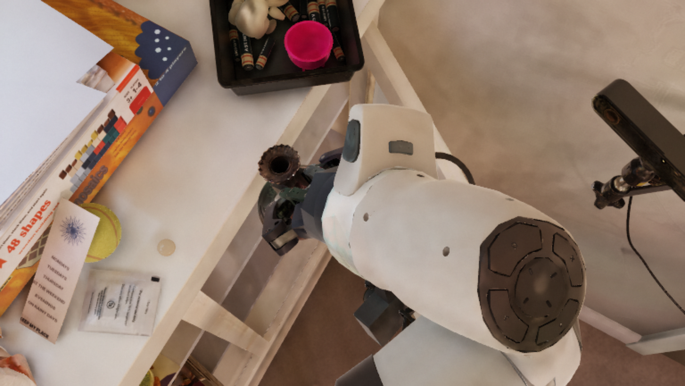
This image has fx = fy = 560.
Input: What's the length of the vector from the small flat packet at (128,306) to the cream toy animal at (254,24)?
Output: 0.353 m.
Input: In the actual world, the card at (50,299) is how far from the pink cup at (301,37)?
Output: 0.414 m.
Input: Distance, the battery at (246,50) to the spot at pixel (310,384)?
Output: 1.157 m.
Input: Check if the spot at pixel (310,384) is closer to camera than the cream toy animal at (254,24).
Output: No.
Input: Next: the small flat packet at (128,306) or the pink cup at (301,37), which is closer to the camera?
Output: The small flat packet.
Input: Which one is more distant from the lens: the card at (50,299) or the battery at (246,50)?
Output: The battery.
